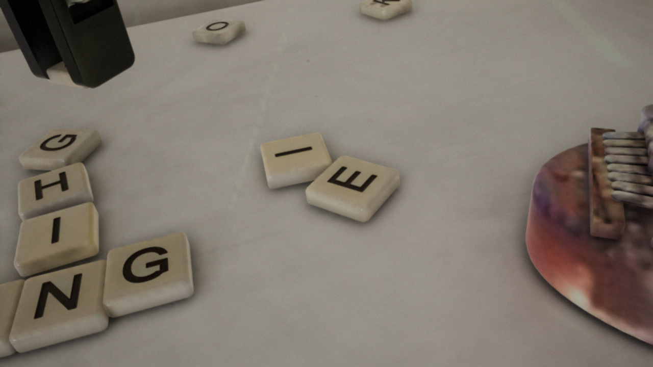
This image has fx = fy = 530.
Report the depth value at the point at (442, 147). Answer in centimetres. 16.0
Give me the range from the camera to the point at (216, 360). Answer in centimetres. 10.7
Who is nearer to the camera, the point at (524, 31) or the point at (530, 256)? point at (530, 256)
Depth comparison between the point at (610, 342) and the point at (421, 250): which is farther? point at (421, 250)
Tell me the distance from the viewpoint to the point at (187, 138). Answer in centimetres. 18.1
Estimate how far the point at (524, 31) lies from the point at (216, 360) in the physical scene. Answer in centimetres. 18.7
